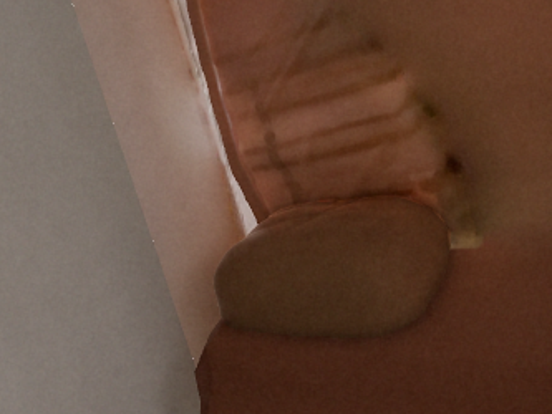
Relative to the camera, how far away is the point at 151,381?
2.043ft

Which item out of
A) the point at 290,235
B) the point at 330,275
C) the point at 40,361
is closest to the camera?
the point at 40,361

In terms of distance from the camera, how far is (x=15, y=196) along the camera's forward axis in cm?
52.0

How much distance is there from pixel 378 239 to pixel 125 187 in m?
0.23

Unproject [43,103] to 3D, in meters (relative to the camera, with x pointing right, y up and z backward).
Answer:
(-0.180, 0.080, -0.546)

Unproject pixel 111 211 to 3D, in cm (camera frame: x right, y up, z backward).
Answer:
(-14.0, -0.4, -59.6)

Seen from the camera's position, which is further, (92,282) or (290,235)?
(290,235)

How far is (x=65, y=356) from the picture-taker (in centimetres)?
54.8

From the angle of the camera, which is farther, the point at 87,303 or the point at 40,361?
the point at 87,303

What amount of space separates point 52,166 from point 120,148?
0.243 ft

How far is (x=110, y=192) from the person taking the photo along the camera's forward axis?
0.60 m

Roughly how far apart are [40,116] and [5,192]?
6.8cm

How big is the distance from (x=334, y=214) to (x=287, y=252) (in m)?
0.07

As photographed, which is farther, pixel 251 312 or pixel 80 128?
pixel 251 312

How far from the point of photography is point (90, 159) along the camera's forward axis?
1.903 feet

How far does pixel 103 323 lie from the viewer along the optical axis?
0.58 metres

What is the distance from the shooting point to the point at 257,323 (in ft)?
2.05

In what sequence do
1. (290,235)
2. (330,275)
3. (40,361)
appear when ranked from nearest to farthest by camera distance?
(40,361) → (330,275) → (290,235)

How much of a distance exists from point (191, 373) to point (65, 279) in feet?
0.58

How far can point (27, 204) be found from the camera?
0.53 metres

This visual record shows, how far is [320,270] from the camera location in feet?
1.88

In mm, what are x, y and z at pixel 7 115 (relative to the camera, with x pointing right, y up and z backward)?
(-197, 67, -519)

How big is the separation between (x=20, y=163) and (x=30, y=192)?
2.3 centimetres
